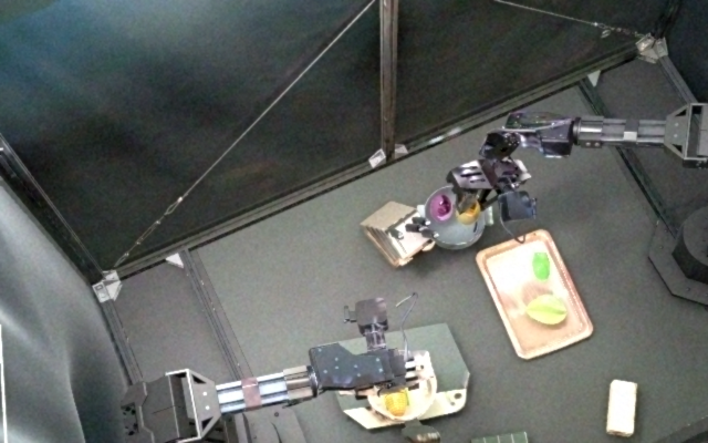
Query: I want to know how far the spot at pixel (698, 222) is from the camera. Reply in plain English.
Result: Somewhere near 1.96m.
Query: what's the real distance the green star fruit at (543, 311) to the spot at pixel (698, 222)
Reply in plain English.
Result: About 0.33m.
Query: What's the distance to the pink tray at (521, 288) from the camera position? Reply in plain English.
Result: It's about 2.01m away.
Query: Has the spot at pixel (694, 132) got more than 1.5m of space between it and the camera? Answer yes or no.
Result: yes
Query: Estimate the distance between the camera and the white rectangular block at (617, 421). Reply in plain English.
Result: 1.88m or so.
